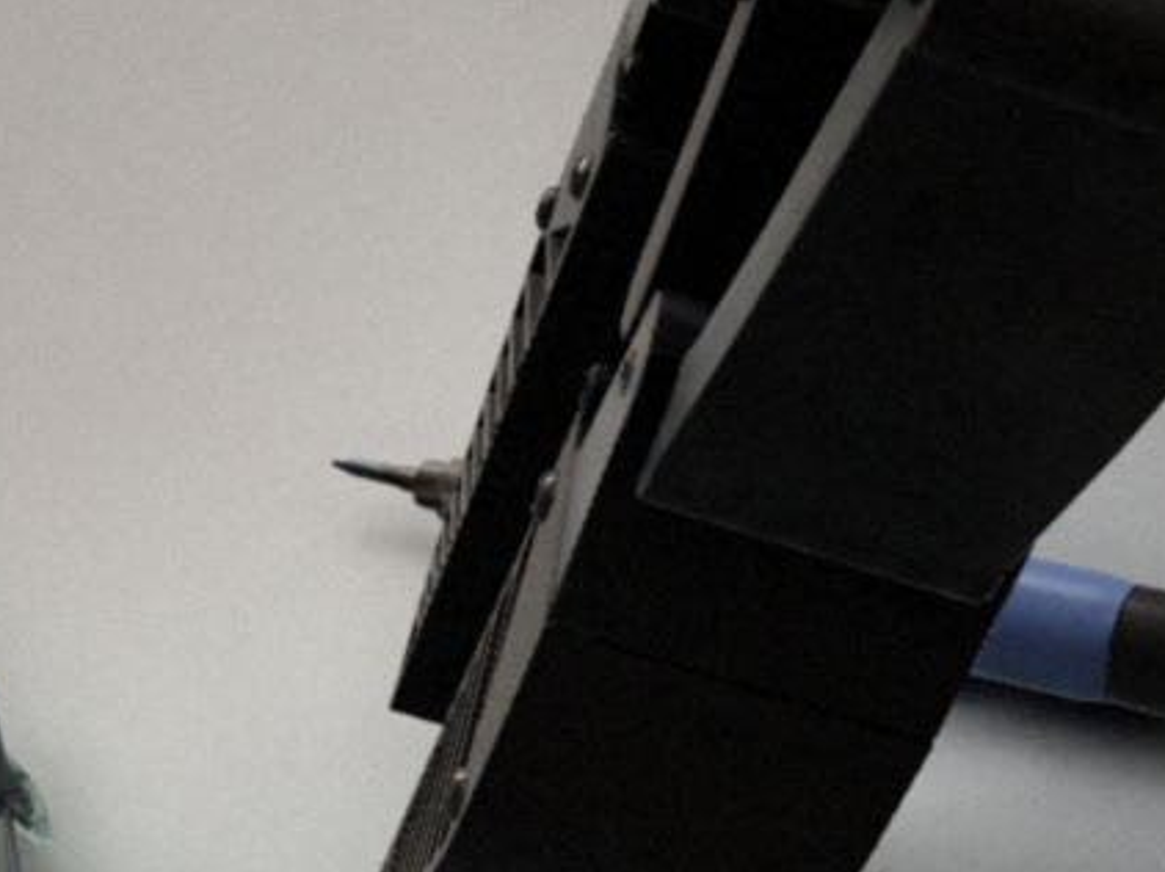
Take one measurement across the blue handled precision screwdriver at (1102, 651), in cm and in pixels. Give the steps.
Real size ≈ 1.2 cm
Edges: (1091, 700), (1120, 576)
Apparent size = √((1120 − 1091)² + (700 − 576)²) = 127 px
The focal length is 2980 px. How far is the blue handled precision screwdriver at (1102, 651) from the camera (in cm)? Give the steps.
Depth = focal length × real size ÷ apparent size = 2980 × 1.2 ÷ 127 = 28.2 cm
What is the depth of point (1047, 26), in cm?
13.7
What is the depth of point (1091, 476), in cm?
17.0
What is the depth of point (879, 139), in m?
0.147
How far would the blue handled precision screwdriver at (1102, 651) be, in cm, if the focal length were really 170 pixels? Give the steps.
Depth = focal length × real size ÷ apparent size = 170 × 1.2 ÷ 127 = 1.6 cm
